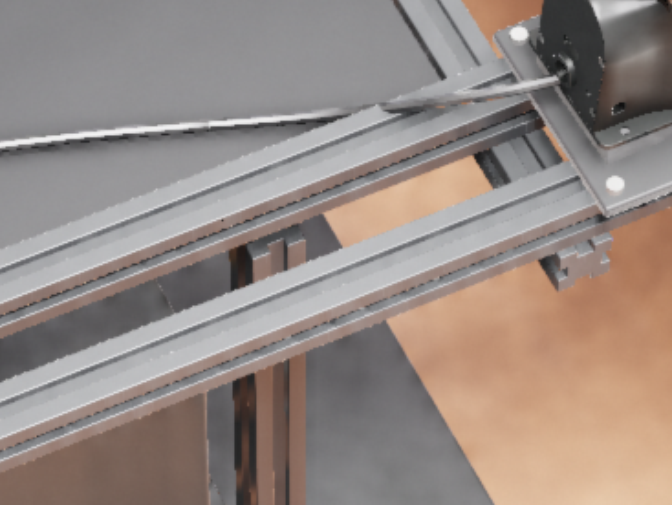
Q1. Which is at less depth: point (379, 399) or point (350, 81)? Tell me briefly.
A1. Looks like point (350, 81).

Q2. Which is nearer in depth, point (205, 167) or point (530, 311)? Answer in a sentence.
A2. That would be point (205, 167).

Q3. How far from the camera would you say point (169, 504) is? Tell me briefly.
A3. About 8.0 feet from the camera.

Q4. i need the depth for point (77, 275)
Tell me briefly.
A4. 6.8 feet or so.

Q5. Please report the distance between the lens and point (559, 10). Answer in a sentence.
A5. Point (559, 10) sits about 6.8 feet away.

Q6. How far is point (169, 504) from point (559, 10)? Tell me briefly.
A6. ~1.7 feet

